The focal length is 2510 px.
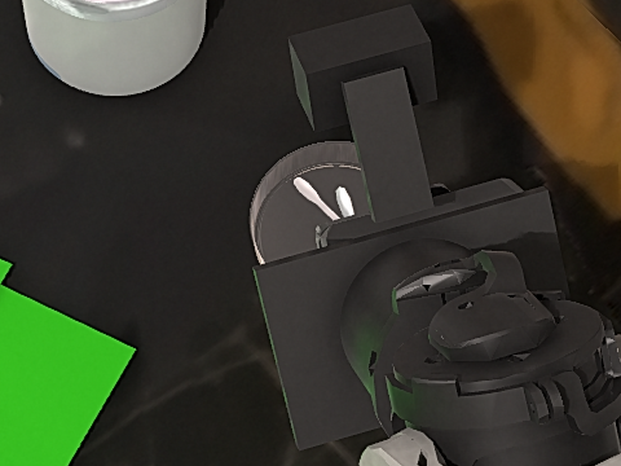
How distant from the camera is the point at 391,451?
0.70 m

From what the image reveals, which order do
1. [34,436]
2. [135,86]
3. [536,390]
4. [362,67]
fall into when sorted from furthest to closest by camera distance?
[135,86], [34,436], [362,67], [536,390]

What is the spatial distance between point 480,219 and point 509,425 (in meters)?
0.15

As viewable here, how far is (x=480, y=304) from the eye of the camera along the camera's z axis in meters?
0.72

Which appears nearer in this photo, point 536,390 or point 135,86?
point 536,390

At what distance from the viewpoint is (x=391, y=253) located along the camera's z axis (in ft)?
2.71

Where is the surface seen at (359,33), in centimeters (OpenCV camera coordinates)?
(1.6, -6.5, 81.2)

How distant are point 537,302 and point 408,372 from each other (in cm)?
4.6

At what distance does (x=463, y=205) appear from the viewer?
85.0cm

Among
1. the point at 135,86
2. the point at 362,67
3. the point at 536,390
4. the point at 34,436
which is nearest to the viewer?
the point at 536,390

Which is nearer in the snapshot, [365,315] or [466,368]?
[466,368]

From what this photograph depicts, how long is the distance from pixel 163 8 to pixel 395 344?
25.0 centimetres

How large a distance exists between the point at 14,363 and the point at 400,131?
0.23 meters

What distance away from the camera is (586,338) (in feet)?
2.31

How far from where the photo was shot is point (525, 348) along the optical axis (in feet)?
2.31

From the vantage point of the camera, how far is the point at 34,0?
0.99 m

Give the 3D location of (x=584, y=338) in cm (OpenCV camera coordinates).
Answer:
(7.7, 3.0, 70.4)

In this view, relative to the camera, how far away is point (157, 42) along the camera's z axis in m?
1.00

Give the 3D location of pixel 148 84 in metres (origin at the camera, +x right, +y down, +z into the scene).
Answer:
(-0.066, -0.061, 1.025)

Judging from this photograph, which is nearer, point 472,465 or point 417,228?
point 472,465

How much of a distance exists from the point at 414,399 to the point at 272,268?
0.447ft

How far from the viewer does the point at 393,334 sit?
2.528 feet

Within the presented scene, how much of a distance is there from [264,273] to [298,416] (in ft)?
0.17
